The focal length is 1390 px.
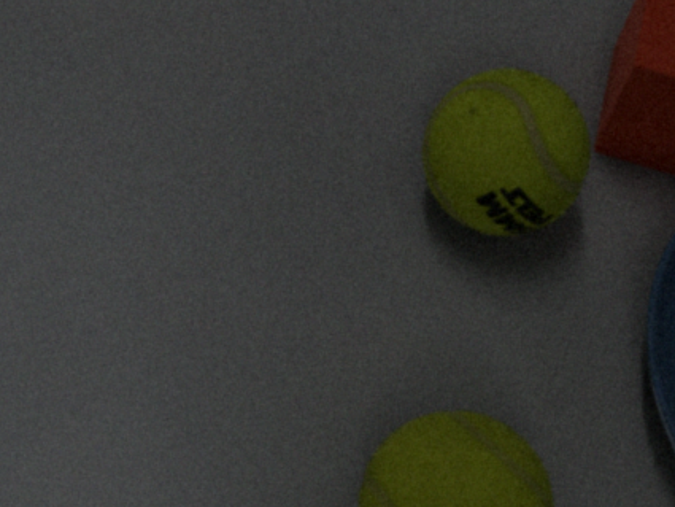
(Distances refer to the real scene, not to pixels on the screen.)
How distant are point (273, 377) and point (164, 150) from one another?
0.113 m

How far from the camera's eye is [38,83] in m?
0.591

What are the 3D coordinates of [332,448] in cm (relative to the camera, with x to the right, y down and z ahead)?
(-0.2, 7.4, 52.3)

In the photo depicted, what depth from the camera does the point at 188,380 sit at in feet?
1.739

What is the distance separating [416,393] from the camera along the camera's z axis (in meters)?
0.539

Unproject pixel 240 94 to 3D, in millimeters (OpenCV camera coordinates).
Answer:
(-42, -68, 602)

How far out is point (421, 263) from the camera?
57.0 centimetres

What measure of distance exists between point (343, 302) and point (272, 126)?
8.9 cm

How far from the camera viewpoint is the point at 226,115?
595 mm

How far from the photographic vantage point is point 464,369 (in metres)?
0.547

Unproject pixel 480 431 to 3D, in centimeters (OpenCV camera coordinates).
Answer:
(4.8, 6.0, 46.5)

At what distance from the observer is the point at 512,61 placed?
2.067 feet

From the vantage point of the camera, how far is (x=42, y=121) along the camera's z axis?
0.582m

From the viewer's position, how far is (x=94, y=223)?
56.0 centimetres
